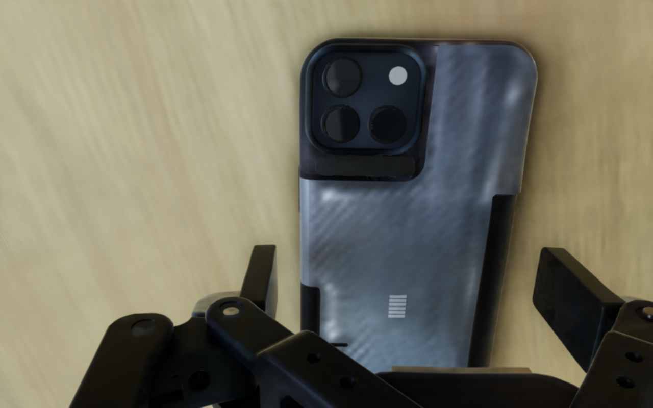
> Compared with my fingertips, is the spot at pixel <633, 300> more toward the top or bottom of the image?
bottom
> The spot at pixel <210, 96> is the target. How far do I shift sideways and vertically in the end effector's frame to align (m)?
left: 0.065m, up: 0.055m
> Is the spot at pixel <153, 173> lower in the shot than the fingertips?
no
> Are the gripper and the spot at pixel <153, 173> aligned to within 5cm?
no
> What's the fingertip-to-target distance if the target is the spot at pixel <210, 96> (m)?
0.085m
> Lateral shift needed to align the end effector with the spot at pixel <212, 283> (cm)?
left: 7.0cm
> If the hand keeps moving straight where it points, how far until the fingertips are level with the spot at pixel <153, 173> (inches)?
0.3in
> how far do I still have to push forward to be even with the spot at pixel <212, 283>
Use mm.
7mm
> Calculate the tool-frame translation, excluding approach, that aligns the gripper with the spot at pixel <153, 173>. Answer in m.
left: 0.087m, up: 0.029m
